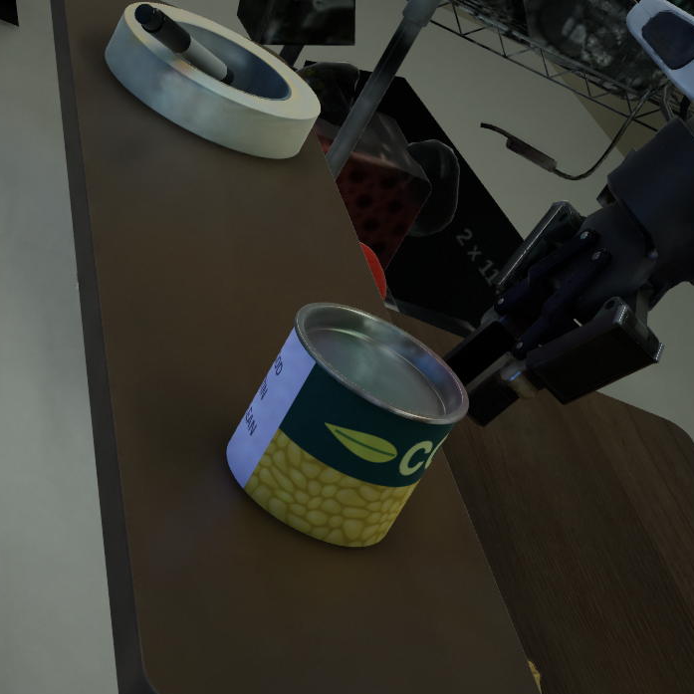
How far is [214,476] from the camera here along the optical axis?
58.4cm

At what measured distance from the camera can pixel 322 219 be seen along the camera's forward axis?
842mm

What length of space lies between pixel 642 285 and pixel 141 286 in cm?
26.7

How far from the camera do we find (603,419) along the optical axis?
1.183 metres

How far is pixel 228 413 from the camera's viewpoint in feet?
2.056

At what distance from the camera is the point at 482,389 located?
0.867 metres

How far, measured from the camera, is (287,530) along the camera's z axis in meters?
0.578

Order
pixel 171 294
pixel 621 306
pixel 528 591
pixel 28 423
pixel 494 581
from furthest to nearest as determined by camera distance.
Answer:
pixel 28 423 → pixel 528 591 → pixel 621 306 → pixel 171 294 → pixel 494 581

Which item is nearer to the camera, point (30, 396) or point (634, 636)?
point (634, 636)

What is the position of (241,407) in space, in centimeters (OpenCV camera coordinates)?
(-3.8, 2.2, 63.6)

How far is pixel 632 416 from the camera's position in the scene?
1.215 meters

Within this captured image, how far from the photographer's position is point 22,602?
1918 mm

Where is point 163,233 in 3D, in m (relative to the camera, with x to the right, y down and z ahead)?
(-0.077, -0.048, 0.734)

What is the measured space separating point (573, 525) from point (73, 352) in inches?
60.74

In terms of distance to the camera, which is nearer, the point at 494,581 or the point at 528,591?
the point at 494,581

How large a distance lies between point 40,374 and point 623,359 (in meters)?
1.638

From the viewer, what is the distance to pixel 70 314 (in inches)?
100.85

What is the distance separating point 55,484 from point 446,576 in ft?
5.252

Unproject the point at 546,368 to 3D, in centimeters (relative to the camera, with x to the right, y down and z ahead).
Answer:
(9.5, 1.0, 83.4)

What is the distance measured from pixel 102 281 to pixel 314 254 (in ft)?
0.505

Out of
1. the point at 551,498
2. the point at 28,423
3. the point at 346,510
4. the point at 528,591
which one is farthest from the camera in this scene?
the point at 28,423

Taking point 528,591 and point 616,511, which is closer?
point 528,591

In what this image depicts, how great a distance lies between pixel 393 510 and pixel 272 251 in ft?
0.710
